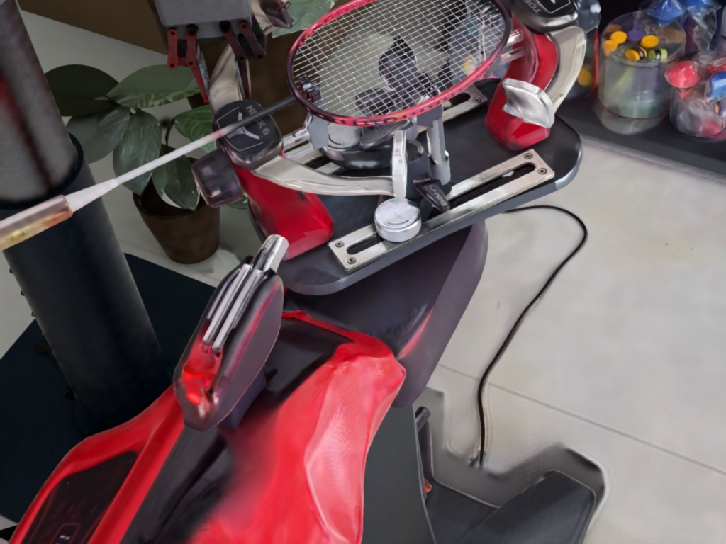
Measured in 3D, the distance from pixel (123, 122) to the black cable at (483, 381) is 0.82 m.
The depth of the black cable at (483, 381) is 2.40 m.
With pixel (469, 170) set to zero depth, pixel (192, 207) sits at 0.88 m.
A string stretched from pixel (469, 170) to pixel (161, 400) would measure 0.47 m.
From the look of it, pixel (551, 0) is 1.44 m from the camera.
